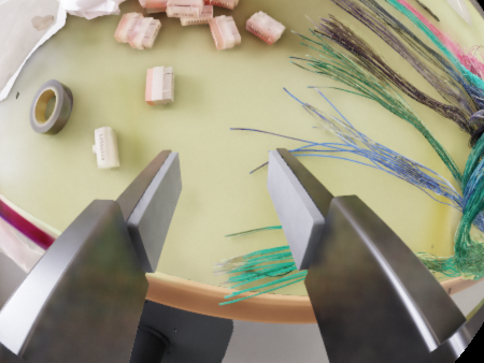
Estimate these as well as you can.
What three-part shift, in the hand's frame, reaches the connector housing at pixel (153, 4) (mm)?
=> 70 millimetres to the left; 124 millimetres up; 125 millimetres forward
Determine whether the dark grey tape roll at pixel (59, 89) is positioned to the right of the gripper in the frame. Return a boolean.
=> false
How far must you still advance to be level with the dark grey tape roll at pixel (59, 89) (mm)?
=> 91 millimetres
